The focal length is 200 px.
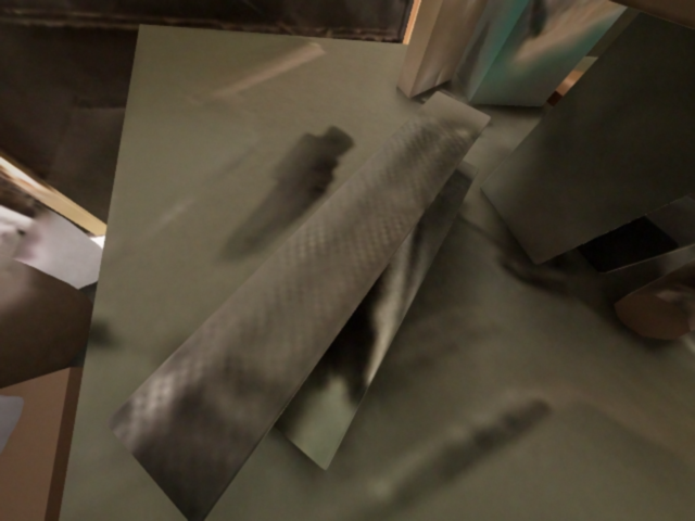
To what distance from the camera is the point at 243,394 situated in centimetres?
4.0

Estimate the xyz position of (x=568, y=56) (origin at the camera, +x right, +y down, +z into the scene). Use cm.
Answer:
(22.3, -20.5, 20.4)

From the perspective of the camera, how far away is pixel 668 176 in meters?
0.08

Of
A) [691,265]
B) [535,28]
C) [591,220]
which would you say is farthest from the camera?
[535,28]

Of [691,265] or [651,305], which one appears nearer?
[651,305]

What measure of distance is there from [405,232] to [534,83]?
0.31 metres

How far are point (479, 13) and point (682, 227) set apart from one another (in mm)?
245

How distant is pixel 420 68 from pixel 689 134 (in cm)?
18.4

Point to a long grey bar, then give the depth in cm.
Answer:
[351, 278], 5.1 cm

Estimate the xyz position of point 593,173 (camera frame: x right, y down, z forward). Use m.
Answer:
(0.115, -0.041, 0.095)

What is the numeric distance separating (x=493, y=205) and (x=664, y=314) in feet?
0.31

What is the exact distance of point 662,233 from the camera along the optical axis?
0.10m

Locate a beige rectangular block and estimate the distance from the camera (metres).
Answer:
(439, 43), 0.182 metres

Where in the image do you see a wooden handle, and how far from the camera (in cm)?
(673, 297), 10.1 cm

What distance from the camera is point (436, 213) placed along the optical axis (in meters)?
0.10

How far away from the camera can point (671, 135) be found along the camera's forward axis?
0.245 feet

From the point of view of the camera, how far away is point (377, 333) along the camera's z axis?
0.226 feet

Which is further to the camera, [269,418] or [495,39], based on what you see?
[495,39]

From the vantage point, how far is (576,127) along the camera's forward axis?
98 mm

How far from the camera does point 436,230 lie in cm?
9.5
